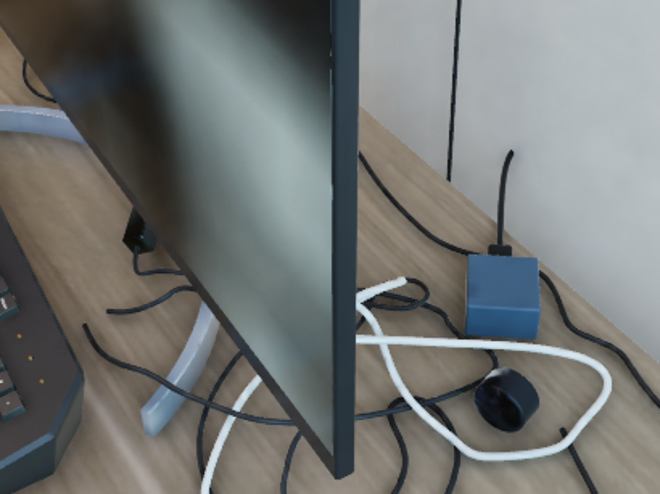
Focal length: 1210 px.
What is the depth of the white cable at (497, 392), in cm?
76.8
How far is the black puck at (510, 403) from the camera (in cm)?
75.4
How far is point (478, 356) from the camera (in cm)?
83.7
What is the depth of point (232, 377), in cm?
83.3
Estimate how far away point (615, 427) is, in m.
0.785
